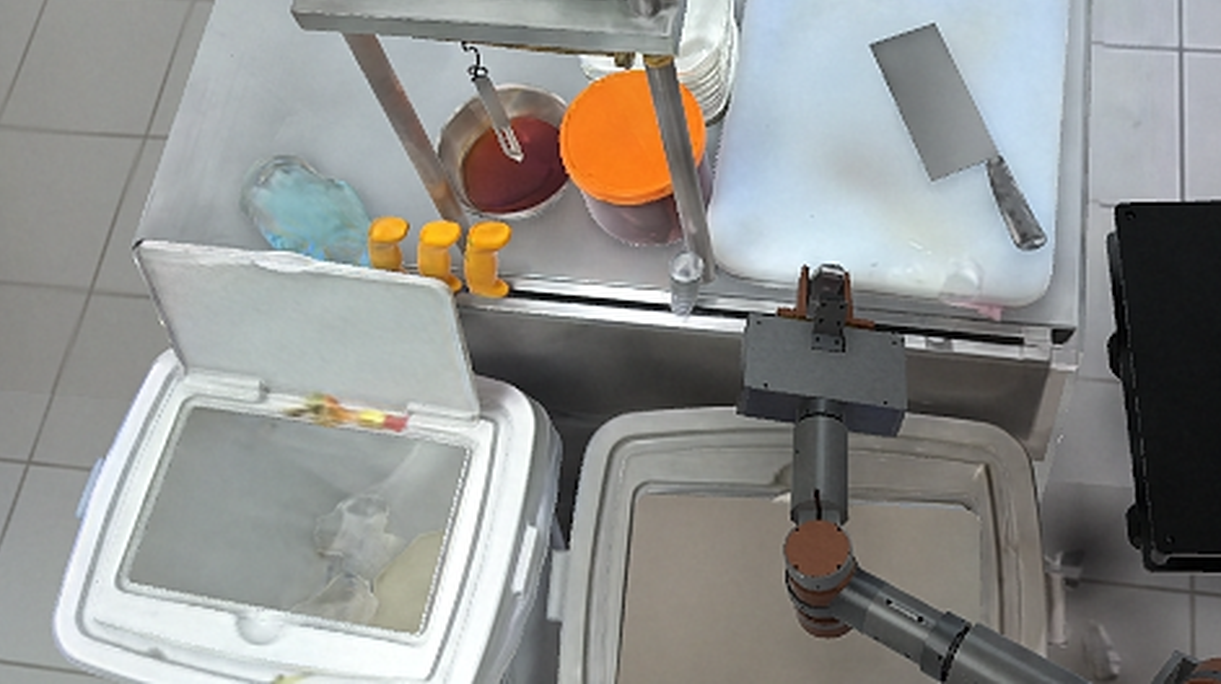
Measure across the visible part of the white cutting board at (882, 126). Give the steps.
True span ~ 34.8 cm
Opposite edges: (726, 115), (1059, 139)
Span in the image = sqrt((1059 - 726)**2 + (139 - 115)**2) = 334 px
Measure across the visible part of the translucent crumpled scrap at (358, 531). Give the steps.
True span ~ 9.8 cm
Opposite edges: (337, 511), (391, 562)
Span in the image = sqrt((391 - 337)**2 + (562 - 511)**2) = 74 px
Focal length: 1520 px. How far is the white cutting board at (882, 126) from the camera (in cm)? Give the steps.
Depth = focal length * true span / span in the image = 1520 * 34.8 / 334 = 158.4 cm
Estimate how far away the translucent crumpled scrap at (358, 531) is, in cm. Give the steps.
Depth = focal length * true span / span in the image = 1520 * 9.8 / 74 = 201.3 cm
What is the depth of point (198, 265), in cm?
160.7
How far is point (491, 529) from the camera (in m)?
1.636
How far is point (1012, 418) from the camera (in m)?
1.647
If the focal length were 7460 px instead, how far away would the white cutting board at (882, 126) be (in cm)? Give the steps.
Depth = focal length * true span / span in the image = 7460 * 34.8 / 334 = 777.3 cm
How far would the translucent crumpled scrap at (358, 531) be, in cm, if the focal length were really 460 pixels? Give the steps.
Depth = focal length * true span / span in the image = 460 * 9.8 / 74 = 60.9 cm
